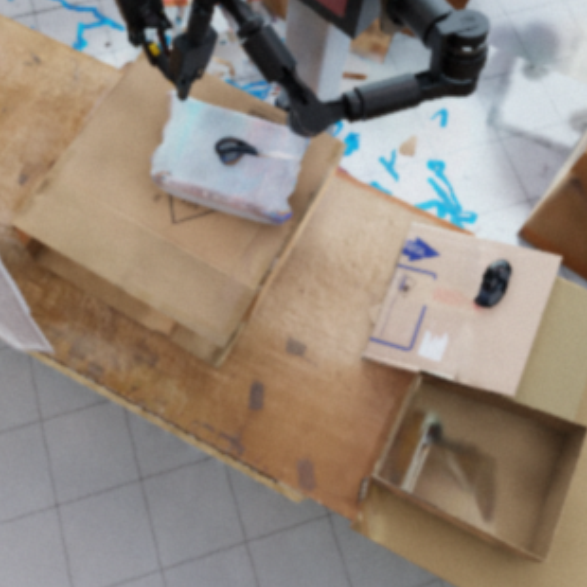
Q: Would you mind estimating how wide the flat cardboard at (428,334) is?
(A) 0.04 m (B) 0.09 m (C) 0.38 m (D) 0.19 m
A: C
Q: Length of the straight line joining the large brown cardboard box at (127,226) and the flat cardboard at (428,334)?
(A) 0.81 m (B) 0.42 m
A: A
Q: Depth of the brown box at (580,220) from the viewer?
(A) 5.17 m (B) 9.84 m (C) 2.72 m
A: C
